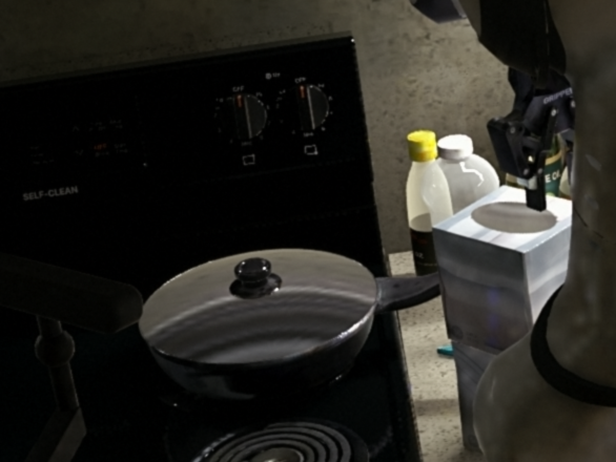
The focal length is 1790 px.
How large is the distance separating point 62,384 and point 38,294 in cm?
8.5

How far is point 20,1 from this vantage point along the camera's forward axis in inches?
84.62

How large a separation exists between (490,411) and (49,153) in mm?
979

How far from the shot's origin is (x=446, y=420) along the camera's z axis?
6.310 ft

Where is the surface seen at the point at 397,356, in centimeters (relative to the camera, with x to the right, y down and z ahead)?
(9.7, 13.6, 194.5)

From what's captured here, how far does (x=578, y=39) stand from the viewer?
42.53 inches

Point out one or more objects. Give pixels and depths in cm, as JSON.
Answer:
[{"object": "black frying pan", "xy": [241, 383], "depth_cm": 186.1}]

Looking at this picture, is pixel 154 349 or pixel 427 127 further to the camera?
pixel 427 127

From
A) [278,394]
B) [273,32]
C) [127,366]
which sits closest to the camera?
[278,394]

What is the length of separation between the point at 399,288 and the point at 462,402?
0.544ft

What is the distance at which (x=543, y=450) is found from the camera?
4.006 feet

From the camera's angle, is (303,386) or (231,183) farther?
(231,183)

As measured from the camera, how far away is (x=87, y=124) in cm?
208.9

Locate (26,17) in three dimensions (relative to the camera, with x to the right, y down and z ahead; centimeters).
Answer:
(-33.7, -25.6, 215.8)

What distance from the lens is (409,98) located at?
2220mm

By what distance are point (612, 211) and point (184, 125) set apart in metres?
1.05

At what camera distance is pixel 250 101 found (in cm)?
206.9

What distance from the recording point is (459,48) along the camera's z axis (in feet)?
7.20
